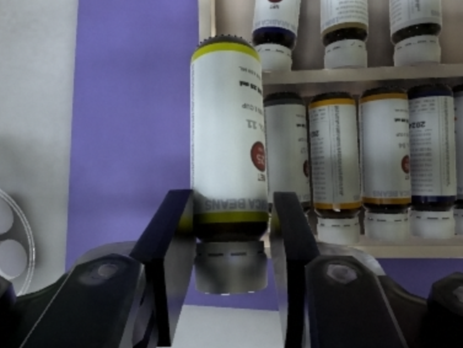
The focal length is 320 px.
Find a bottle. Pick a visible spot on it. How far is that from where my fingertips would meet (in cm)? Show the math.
Where the fingertips would meet: pixel (231, 220), depth: about 9.8 cm
Bottle: pixel (333, 127), depth: about 16.0 cm
Forward = object depth - fingertip depth = 16.0 - 9.8 = 6.2 cm
Right of the fingertips: about 4.9 cm
Down from the fingertips: about -3.5 cm
Total distance = sqrt(forward^2 + right^2 + down^2) = sqrt(6.2^2 + 4.9^2 + (-3.5)^2) = 8.6 cm
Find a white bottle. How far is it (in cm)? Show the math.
Location: (214, 81)
Edge pixels: (221, 34), (231, 241)
Size in pixels = sqrt((231 - 221)^2 + (241 - 34)^2) = 207 px
Real size: about 6.3 cm
Distance from the camera = focal length * real size / size in pixels = 320 * 6.3 / 207 = 9.7 cm
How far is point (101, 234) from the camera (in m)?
0.19
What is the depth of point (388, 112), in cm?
15.9
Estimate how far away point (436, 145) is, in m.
0.16
